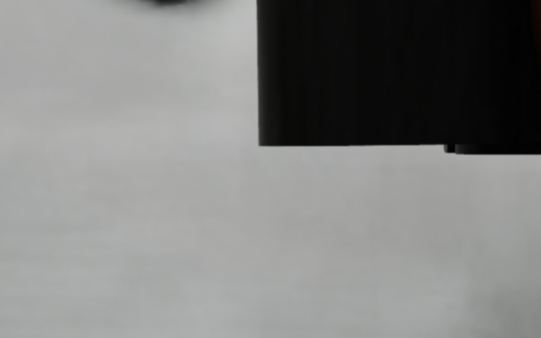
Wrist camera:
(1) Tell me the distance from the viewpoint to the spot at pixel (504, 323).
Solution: about 13.2 cm
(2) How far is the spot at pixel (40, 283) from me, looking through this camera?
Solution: about 11.0 cm
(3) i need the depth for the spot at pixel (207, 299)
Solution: about 11.7 cm
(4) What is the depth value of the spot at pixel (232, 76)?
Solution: about 12.8 cm
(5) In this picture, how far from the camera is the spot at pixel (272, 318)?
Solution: about 11.9 cm
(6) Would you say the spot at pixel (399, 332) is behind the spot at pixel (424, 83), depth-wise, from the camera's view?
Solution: yep
